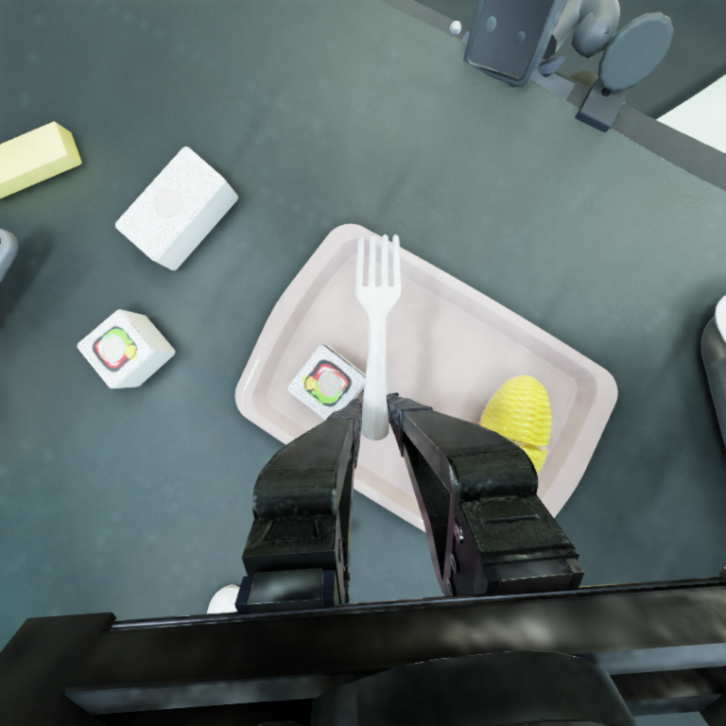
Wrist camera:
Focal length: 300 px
Query: What depth does the camera see the spot at pixel 522,709 at?
Result: 3.8 cm
Query: How much distance separates the camera from the white fork seen at 379,309?
Result: 14.6 cm
Query: Tell me how far into the scene the yellow block seen at 19,169 sits, measured from the camera.
Result: 20.5 cm
Query: Which one is farther, camera-wise: the spot at pixel 181,716 or the spot at pixel 157,66?
Result: The spot at pixel 157,66
Query: Please compare the spot at pixel 482,112 and the spot at pixel 564,62 and say which is nearer to the camera.
Result: The spot at pixel 482,112
Query: Kindly provide the distance between the yellow block seen at 19,169 and the spot at pixel 181,716.
Result: 32.3 cm
Query: Estimate how far from the lens the spot at pixel 220,165 is.
Result: 21.3 cm
